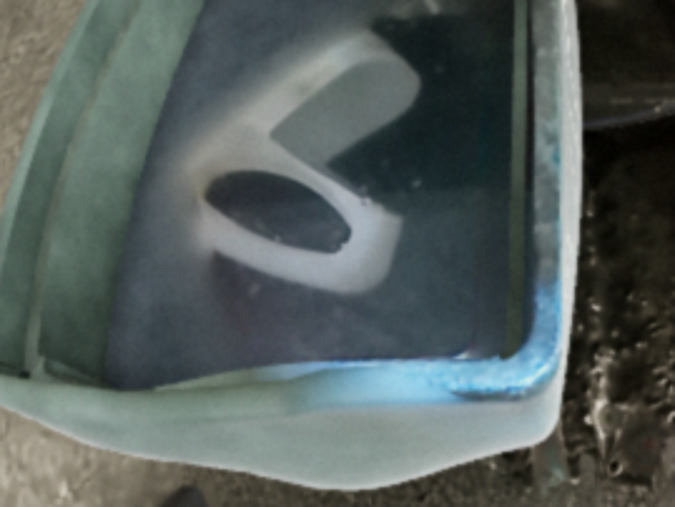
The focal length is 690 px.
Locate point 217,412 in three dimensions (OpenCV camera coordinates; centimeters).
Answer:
(-6.7, 8.4, 36.4)

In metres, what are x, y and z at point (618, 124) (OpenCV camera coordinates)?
(0.345, -0.171, 0.807)

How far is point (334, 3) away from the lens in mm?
627

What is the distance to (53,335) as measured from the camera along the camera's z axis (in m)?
0.495

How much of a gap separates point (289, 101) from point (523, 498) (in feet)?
1.536

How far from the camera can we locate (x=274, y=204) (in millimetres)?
543

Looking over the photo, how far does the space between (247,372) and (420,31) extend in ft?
1.099

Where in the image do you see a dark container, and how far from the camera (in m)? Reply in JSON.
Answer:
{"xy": [653, 94], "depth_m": 0.794}

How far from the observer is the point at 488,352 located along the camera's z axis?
43.0 cm

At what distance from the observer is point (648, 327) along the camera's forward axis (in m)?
0.710

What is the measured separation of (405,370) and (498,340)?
5.24 inches

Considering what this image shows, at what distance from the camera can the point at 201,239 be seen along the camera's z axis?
1.821 ft

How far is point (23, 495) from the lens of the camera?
3.050 feet

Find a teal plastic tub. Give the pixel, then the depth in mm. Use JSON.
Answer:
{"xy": [109, 46], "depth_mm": 595}

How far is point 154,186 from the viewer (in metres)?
0.602
